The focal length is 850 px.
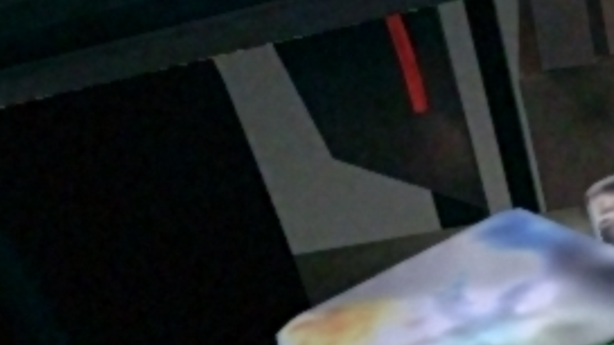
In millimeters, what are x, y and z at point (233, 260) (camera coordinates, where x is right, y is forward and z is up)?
(-39, 469, -48)

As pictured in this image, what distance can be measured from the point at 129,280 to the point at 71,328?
0.200 ft

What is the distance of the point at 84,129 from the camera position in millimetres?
434

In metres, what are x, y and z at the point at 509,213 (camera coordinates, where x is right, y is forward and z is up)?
(0.081, 0.335, -0.016)

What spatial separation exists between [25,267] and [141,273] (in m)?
0.074

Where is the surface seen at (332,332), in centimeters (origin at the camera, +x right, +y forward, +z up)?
(0.9, 29.9, -5.7)

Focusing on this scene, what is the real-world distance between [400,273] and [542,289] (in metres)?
0.059

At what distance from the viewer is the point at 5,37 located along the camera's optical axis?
0.557 ft

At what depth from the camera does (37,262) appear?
19.51 inches

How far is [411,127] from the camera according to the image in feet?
1.441

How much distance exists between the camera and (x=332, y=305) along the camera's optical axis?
31.6cm

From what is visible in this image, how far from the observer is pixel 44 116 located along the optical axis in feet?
1.425

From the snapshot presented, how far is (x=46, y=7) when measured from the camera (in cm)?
15.8

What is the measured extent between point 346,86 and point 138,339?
19.7 cm

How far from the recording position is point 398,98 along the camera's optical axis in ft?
1.422

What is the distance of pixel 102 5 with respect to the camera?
155mm
